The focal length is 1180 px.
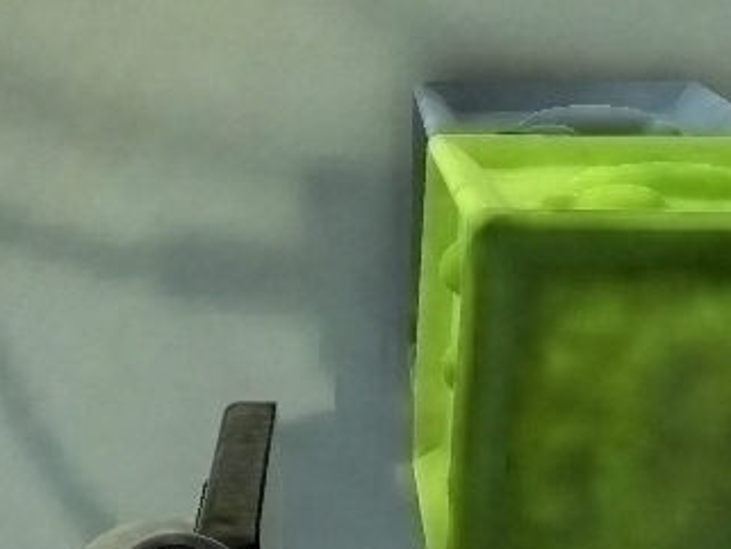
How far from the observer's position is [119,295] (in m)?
0.24

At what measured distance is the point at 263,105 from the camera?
22.7 cm

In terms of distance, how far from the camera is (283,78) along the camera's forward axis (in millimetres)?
225

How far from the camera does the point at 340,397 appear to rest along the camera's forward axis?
0.807 feet

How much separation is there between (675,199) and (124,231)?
0.12 meters

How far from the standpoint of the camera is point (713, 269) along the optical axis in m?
0.13

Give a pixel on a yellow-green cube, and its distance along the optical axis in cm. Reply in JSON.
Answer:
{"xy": [629, 440], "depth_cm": 13.0}

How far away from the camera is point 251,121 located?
0.747ft

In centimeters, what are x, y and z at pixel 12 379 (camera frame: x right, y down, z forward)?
(-7.3, 2.2, 24.4)

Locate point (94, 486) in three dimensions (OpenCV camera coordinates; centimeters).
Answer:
(-5.8, 4.6, 25.2)

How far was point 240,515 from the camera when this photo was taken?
12.1 cm

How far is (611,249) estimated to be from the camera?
12.5 centimetres
